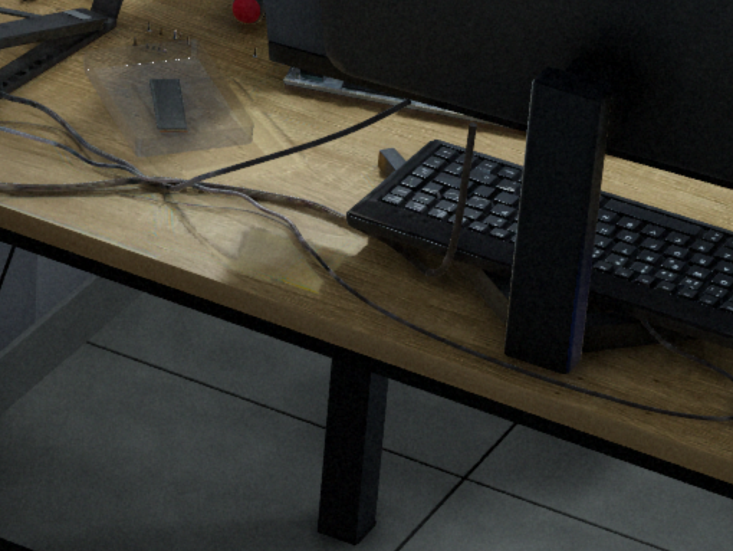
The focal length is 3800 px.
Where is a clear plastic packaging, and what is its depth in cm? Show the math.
Location: (193, 66)
Edge pixels: (105, 105), (232, 89)
Apparent size = √((232 - 105)² + (105 - 89)²) = 128 px
Real size ≈ 9.8 cm
Distance from the camera = focal length × real size / apparent size = 3800 × 9.8 / 128 = 290.9 cm
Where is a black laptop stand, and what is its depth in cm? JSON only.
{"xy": [58, 48], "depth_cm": 292.1}
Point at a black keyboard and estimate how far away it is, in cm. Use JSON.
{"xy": [727, 272], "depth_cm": 267.2}
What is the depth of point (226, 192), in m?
2.748
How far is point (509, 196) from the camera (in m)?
2.739
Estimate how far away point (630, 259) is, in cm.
268.0
